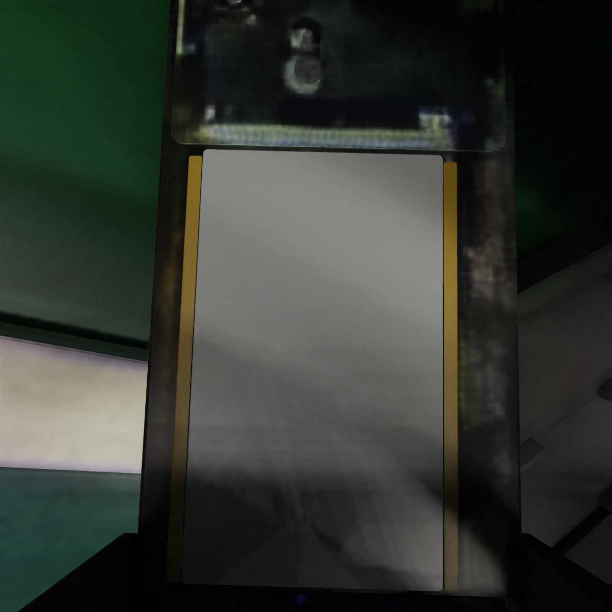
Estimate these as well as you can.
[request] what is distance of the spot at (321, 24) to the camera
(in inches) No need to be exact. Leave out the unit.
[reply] 4
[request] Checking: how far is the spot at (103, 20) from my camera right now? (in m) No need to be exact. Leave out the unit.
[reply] 0.16
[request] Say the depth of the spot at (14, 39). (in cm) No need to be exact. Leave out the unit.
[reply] 15
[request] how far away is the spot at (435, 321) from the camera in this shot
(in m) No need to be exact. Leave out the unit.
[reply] 0.10
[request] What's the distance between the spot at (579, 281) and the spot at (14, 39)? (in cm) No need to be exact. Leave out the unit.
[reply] 26
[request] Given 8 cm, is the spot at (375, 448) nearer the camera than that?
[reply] No.
